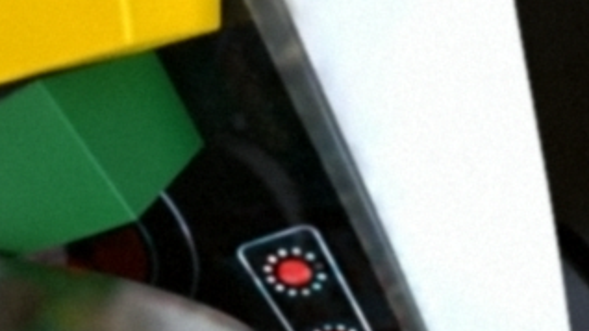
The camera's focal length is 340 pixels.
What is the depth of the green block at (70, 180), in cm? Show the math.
True span ≈ 2.6 cm
Opposite edges: (21, 87), (98, 232)
Apparent span = sqrt((98 - 21)^2 + (232 - 87)^2) = 164 px
Depth = focal length * true span / apparent span = 340 * 2.6 / 164 = 5.4 cm
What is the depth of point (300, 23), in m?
0.078
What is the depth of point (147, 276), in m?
0.126
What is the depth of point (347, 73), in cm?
8.2
